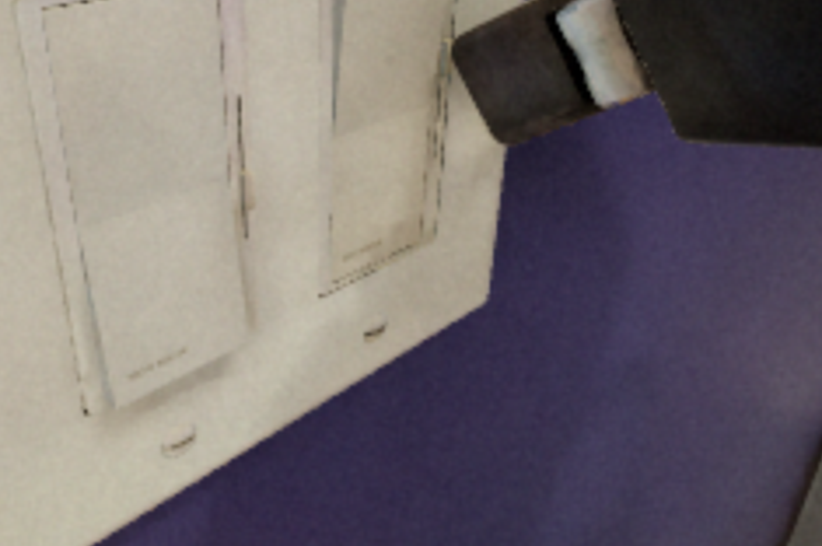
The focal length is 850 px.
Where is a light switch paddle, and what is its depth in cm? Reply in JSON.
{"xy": [117, 103], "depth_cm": 11.3}
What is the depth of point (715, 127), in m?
0.101
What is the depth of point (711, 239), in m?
0.320
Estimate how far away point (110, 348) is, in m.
0.125
